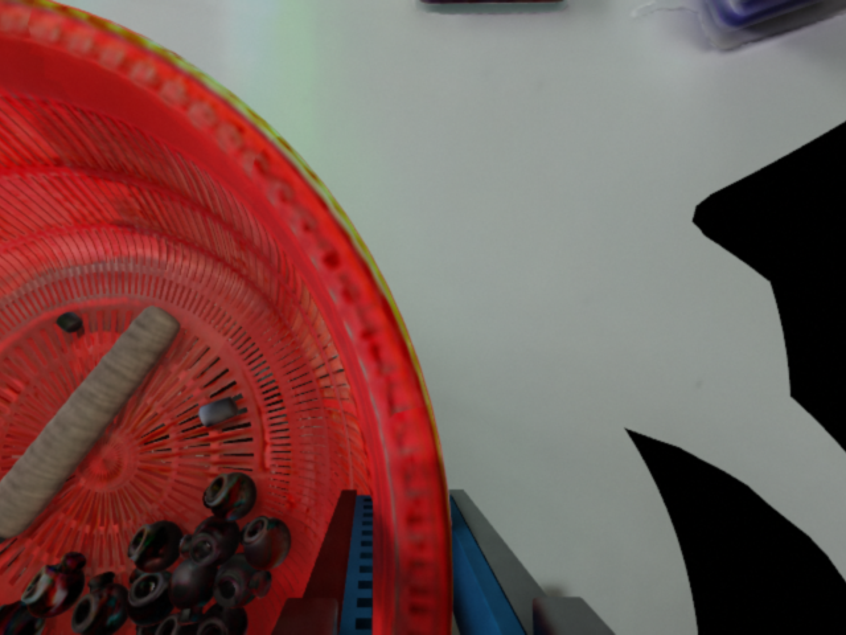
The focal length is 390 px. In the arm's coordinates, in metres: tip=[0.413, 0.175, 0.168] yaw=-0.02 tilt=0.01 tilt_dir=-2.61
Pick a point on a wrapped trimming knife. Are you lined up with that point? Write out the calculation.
Wrapped trimming knife: at (120, 367)
Where the gripper would land: (391, 444)
Gap right in the picture ≈ -0.101 m
Gap up in the picture ≈ 0.036 m
Picture right, in the arm's axes = (cos(yaw), sin(yaw)) = (cos(-0.02), sin(-0.02)) = (1.000, -0.020)
Picture up, in the arm's axes = (-sin(yaw), cos(yaw)) = (0.020, 1.000)
Move = gap right × picture right + gap up × picture up = -0.101 × (1.000, -0.020) + 0.036 × (0.020, 1.000) = (-0.100, 0.038) m
Goal = tip + move = (0.413, 0.175) + (-0.100, 0.038) = (0.313, 0.213) m
Distance to move = √((-0.100)² + 0.038²) = 0.107 m
Lined up (within 0.02 m)? 0.107 ≥ 0.02, so no
